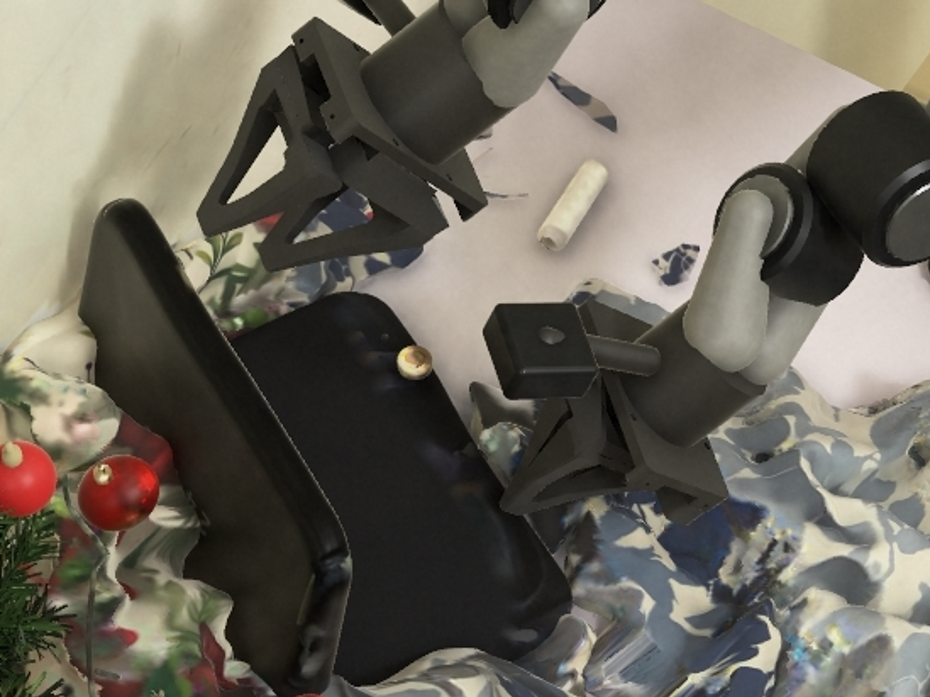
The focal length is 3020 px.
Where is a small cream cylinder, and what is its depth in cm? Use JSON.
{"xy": [586, 194], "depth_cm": 162.2}
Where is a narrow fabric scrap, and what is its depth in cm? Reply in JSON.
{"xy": [595, 105], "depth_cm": 167.1}
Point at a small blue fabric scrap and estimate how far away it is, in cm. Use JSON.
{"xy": [675, 262], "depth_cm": 161.5}
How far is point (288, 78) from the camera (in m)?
1.308
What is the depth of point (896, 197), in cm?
134.9
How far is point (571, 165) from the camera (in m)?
1.650
